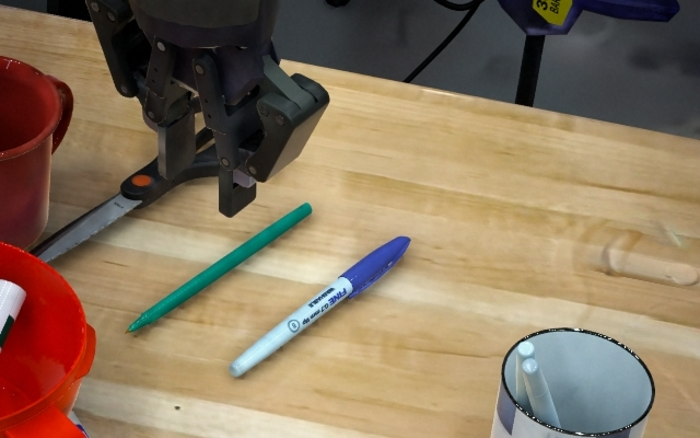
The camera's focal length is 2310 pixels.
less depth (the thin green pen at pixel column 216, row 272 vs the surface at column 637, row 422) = surface at column 637, row 422
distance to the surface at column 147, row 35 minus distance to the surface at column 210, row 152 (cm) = -21.8
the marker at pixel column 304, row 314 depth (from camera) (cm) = 123.8
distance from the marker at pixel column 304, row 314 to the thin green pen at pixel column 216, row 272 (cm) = 5.9
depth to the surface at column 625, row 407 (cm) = 113.1
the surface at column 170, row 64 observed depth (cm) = 110.8
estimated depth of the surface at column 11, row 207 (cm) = 124.2
